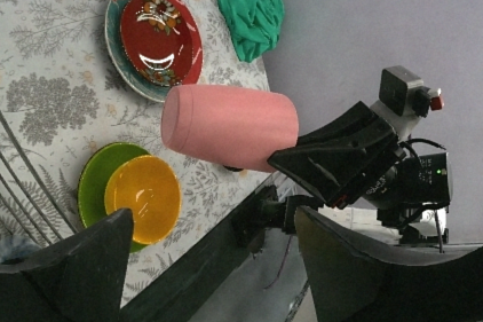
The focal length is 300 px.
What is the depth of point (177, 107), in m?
0.22
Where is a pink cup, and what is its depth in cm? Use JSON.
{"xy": [232, 142], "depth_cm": 23.7}
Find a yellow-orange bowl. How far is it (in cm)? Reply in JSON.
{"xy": [151, 186], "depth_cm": 41.2}
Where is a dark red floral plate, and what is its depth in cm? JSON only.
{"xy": [164, 47], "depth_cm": 46.1}
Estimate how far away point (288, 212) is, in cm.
60.7
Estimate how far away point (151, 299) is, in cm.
43.7
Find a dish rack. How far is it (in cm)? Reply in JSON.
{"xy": [61, 212], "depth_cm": 22.1}
